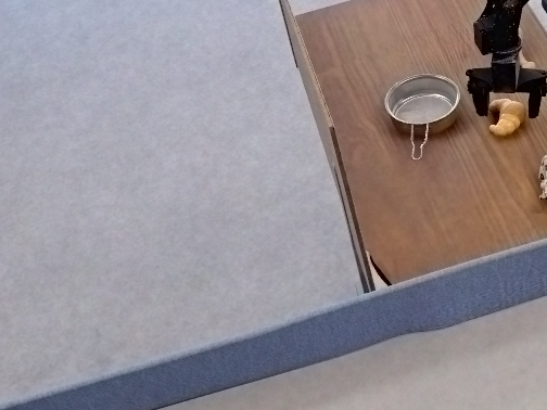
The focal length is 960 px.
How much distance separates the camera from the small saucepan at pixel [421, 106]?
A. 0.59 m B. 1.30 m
B
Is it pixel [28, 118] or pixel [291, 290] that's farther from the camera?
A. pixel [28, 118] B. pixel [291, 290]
A
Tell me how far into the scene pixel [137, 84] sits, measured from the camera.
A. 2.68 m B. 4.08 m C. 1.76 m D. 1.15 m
A
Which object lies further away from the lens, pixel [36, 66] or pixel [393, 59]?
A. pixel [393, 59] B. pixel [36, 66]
B
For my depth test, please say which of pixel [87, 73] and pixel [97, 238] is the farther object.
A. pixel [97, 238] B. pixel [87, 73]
B
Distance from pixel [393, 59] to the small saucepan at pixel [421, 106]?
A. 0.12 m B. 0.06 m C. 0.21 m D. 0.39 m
A
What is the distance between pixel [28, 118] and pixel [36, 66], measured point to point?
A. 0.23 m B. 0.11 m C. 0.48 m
A
